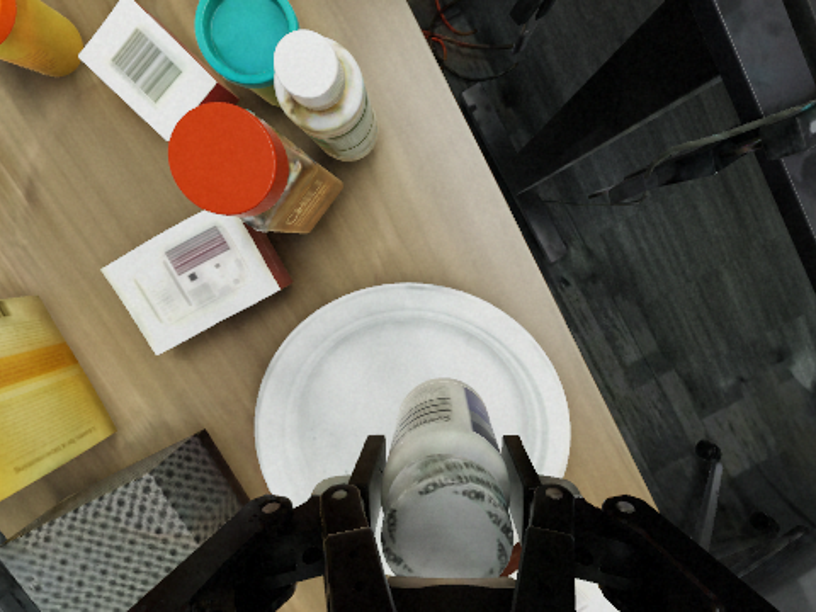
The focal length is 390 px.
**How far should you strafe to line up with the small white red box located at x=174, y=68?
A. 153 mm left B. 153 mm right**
A

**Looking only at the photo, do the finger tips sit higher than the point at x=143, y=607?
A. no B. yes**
B

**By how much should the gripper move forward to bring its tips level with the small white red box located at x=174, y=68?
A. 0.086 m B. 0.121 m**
A

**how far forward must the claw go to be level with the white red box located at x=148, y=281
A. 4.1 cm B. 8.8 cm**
B

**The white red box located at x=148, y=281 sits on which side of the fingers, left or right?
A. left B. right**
A

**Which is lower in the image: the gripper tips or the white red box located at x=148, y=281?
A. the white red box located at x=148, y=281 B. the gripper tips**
B

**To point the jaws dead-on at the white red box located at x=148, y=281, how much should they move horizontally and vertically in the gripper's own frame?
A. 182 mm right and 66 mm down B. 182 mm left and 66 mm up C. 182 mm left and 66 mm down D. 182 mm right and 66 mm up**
B

